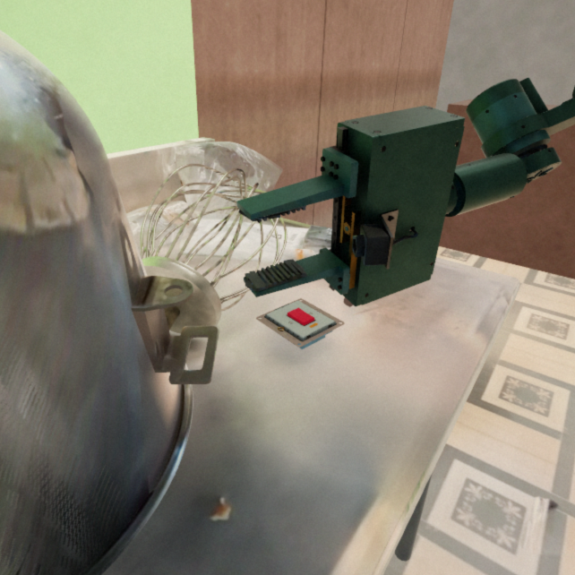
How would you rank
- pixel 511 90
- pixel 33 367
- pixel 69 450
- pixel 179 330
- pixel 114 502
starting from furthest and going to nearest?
1. pixel 179 330
2. pixel 511 90
3. pixel 114 502
4. pixel 69 450
5. pixel 33 367

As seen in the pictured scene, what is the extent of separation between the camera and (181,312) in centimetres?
53.3

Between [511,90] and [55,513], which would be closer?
[55,513]

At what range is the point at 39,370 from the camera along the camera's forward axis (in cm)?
22.6

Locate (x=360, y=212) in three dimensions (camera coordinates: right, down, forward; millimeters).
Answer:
(56, -57, 334)

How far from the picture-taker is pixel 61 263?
0.225 meters

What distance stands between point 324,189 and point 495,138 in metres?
0.223

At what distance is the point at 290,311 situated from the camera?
583mm

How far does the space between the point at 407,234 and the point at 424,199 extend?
3.1 cm

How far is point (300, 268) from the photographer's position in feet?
1.164

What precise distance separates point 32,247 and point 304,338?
1.196 feet

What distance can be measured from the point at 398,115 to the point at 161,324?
24.5 centimetres

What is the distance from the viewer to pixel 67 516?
0.271 m

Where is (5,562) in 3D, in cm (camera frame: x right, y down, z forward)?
(-16.1, 15.7, 25.1)

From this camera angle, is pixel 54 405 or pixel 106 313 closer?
pixel 54 405

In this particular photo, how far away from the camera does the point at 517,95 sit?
42.3 cm

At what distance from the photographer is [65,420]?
0.249m

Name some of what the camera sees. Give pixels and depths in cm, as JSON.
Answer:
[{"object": "wire whisk", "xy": [210, 313], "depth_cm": 51.6}]
